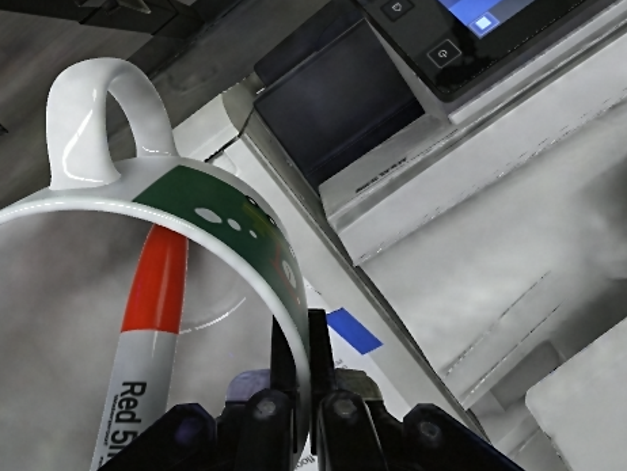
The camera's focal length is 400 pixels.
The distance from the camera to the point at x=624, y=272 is 0.376 metres.
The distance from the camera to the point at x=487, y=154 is 0.307 metres.
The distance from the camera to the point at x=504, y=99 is 0.330 metres.
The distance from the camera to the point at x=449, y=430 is 0.107 metres.
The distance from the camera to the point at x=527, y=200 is 0.355 metres.
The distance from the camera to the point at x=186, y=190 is 0.117 metres.
